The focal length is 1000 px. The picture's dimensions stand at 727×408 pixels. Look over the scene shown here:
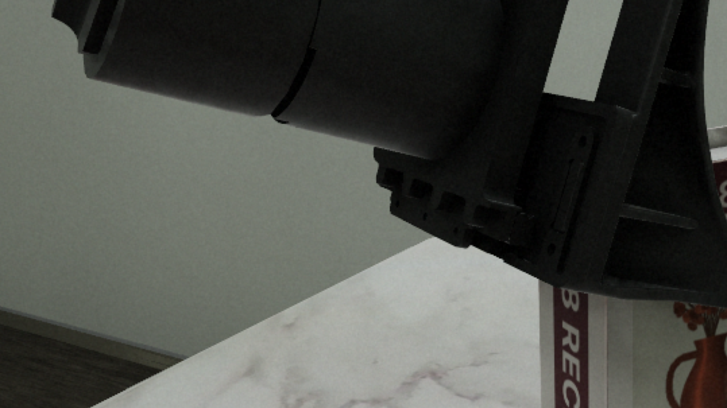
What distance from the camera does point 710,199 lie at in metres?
0.298

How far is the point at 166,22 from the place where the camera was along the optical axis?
24.1cm

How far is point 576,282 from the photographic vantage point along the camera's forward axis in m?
0.262

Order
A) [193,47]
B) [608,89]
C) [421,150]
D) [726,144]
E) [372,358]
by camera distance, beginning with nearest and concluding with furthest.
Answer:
[193,47] → [608,89] → [421,150] → [726,144] → [372,358]

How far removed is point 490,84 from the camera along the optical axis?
27.8 centimetres

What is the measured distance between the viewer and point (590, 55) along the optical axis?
5.539 feet

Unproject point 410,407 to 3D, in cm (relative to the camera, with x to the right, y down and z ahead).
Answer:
(3.1, 13.3, 64.9)

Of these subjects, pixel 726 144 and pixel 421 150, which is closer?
pixel 421 150

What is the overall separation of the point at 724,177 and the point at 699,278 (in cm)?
4.8

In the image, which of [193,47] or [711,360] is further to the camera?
[711,360]

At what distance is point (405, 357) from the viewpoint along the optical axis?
2.392ft

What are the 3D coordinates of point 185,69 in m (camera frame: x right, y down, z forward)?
(-0.045, -0.034, 0.251)

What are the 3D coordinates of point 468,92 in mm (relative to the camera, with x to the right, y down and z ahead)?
(29, -31, 276)

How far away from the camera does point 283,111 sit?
0.270 meters

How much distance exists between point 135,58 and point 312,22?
4.5 cm

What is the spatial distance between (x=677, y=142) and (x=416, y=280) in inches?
24.19

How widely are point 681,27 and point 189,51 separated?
0.131 meters

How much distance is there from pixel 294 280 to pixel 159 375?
149.4 cm

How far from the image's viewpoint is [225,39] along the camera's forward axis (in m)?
0.248

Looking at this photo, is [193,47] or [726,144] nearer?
[193,47]

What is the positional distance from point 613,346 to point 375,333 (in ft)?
1.497

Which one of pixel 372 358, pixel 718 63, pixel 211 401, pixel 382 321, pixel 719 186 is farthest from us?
pixel 718 63

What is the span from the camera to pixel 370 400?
663 mm
